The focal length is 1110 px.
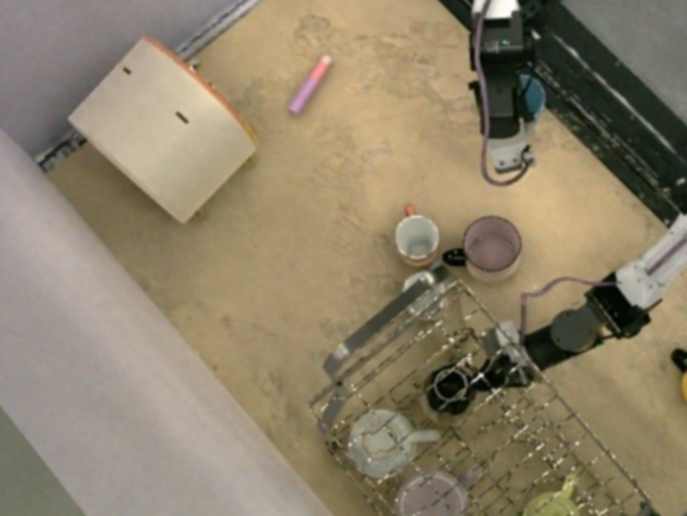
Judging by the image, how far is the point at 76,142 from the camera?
6.385ft

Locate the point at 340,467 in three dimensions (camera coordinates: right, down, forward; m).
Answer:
(-0.004, 0.326, 1.731)

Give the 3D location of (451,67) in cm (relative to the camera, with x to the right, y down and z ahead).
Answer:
(18.4, -32.5, 189.0)

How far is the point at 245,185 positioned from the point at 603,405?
687mm

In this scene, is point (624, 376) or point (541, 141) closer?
point (624, 376)

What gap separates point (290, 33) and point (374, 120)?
22.2 cm

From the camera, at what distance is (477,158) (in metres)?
1.840

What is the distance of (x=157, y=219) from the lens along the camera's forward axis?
1.878m

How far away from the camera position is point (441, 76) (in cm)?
188.8

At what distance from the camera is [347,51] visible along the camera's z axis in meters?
1.920

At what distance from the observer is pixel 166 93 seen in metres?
1.654

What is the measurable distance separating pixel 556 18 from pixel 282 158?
1.724 feet

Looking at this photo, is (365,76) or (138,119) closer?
(138,119)

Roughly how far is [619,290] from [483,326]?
1.013ft

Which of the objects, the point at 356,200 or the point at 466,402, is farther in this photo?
the point at 356,200

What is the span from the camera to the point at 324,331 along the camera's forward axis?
1792 mm

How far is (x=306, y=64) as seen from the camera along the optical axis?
1.923 m

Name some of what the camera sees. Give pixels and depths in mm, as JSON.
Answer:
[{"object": "purple cup", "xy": [495, 252], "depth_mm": 1786}, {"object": "cream rounded box", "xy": [186, 155], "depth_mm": 1668}, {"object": "orange cup", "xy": [420, 243], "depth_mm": 1805}]
